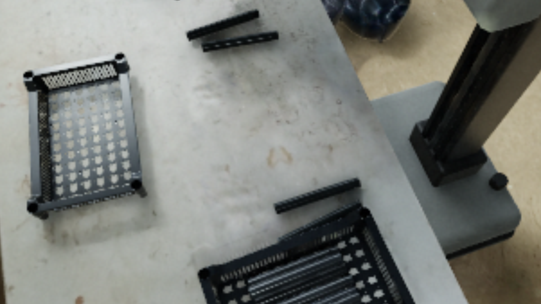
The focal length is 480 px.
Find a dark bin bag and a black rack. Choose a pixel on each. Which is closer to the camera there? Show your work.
Dark bin bag: pixel (385, 8), depth ~ 157.0 cm
Black rack: pixel (36, 89), depth ~ 78.6 cm
Compare the depths: 78.6 < 157.0
Closer to the camera: black rack
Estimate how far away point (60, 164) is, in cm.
76.5
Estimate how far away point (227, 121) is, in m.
0.795
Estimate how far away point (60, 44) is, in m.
0.863
